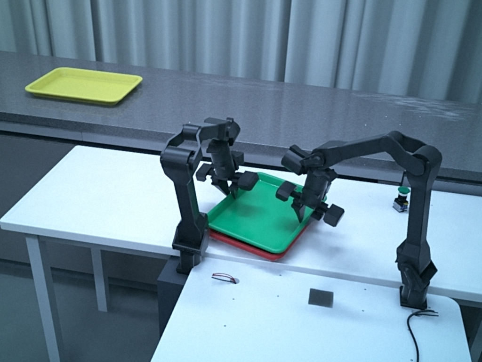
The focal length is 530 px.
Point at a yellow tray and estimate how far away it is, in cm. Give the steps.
Position in the image: (54, 80)
Endpoints: (36, 80), (130, 91)
Size in the image = √((130 − 36)² + (91 − 80)²) = 95 px
Physical size ≈ 40.3 cm
Depth = focal length × physical size / size in the image = 530 × 40.3 / 95 = 224.8 cm
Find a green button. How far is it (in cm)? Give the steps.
Position in the image: (402, 193)
Endpoints: (398, 212), (405, 186)
Size in the image = √((405 − 398)² + (212 − 186)²) = 27 px
Physical size ≈ 8.3 cm
Depth = focal length × physical size / size in the image = 530 × 8.3 / 27 = 162.9 cm
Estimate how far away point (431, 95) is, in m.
2.332
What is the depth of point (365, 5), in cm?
220.7
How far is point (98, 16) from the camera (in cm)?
248.2
